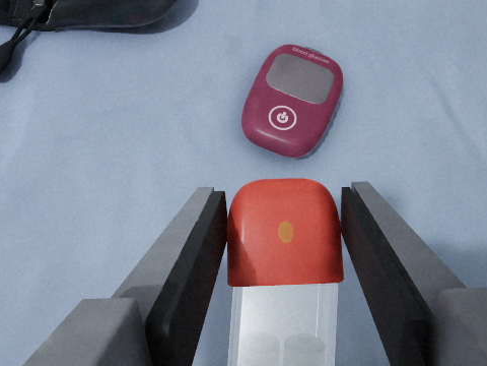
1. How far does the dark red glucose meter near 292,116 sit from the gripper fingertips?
4.8 inches
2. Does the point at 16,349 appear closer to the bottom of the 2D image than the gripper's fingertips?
yes
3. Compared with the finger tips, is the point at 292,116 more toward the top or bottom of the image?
top
